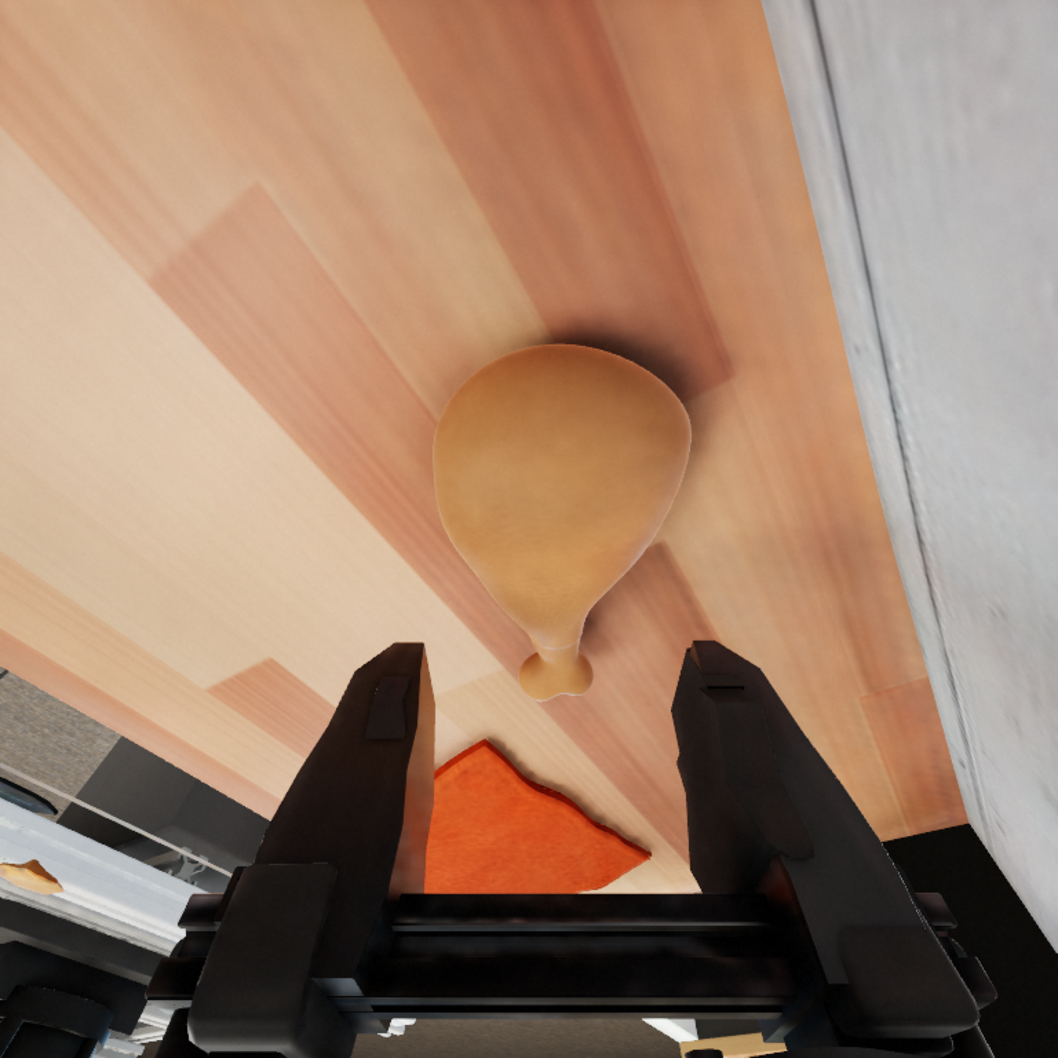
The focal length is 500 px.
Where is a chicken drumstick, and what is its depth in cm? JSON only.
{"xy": [533, 486], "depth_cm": 8.3}
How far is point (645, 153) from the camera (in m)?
0.08
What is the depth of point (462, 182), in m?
0.09
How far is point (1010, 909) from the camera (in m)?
0.18
